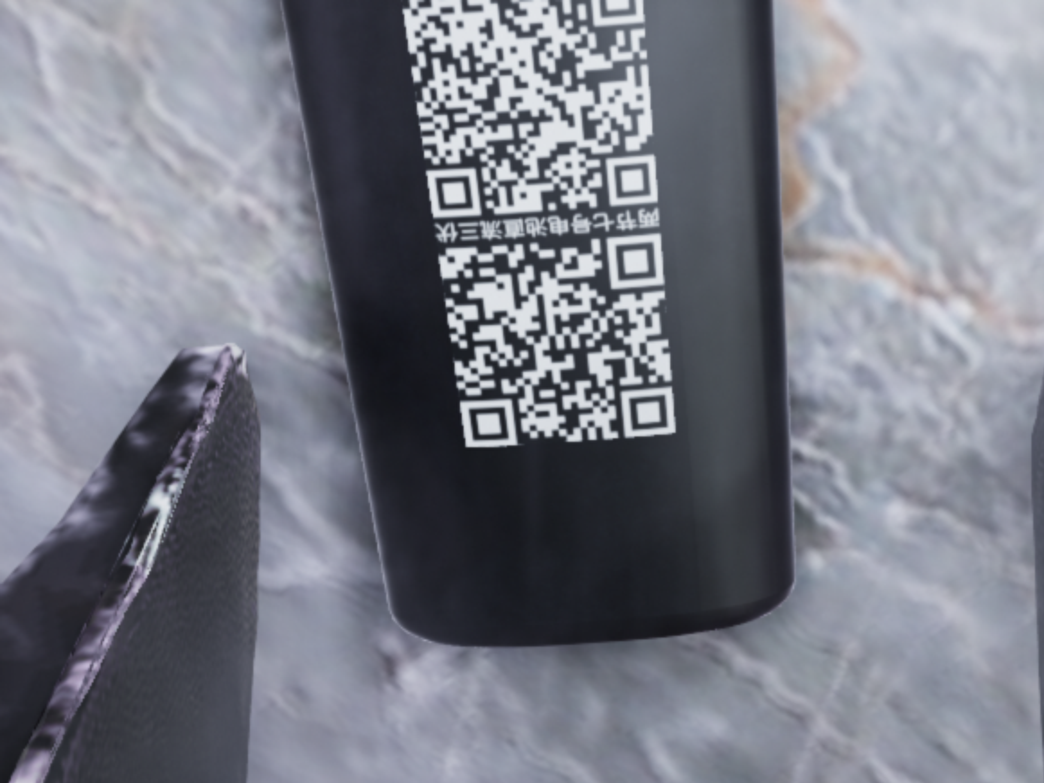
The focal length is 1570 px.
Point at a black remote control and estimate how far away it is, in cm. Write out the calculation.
Location: (620, 315)
Opposite edges: (338, 326), (785, 309)
Span in the image = √((785 − 338)² + (326 − 309)²) = 447 px
Actual span ≈ 3.9 cm
Distance from the camera = focal length × actual span ÷ span in the image = 1570 × 3.9 ÷ 447 = 13.7 cm
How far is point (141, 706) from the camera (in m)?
0.111
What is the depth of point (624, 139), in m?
0.129
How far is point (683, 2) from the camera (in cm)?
12.4
